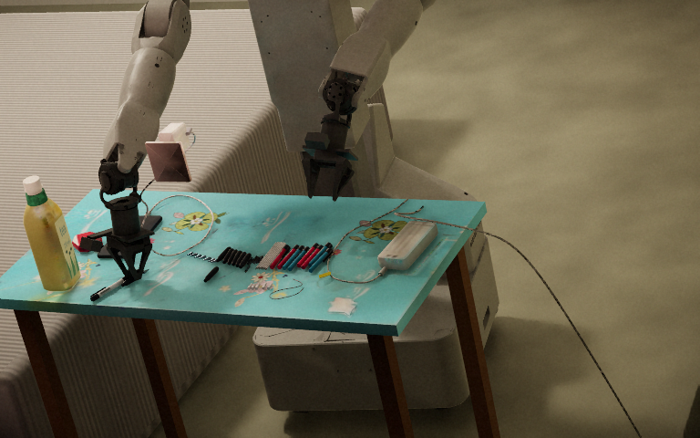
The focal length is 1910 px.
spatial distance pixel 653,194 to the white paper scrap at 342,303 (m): 1.83
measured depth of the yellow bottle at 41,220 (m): 3.89
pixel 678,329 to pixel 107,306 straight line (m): 1.53
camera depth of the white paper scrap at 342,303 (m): 3.70
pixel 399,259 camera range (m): 3.76
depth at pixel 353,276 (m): 3.79
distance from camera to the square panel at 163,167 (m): 3.63
